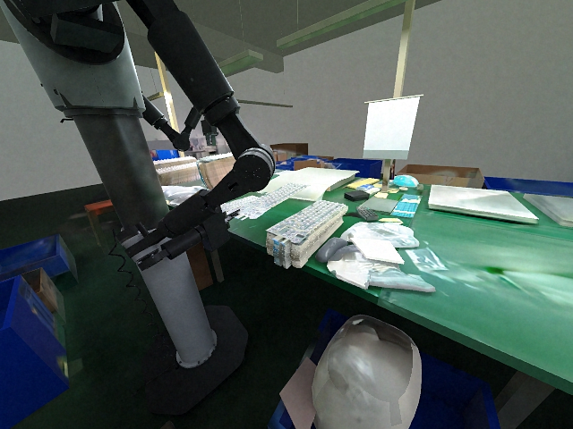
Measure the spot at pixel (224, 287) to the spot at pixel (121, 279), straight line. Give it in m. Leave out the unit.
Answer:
0.979
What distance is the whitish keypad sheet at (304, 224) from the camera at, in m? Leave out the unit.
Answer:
0.611
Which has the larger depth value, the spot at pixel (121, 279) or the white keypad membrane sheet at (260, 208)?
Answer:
spot at pixel (121, 279)
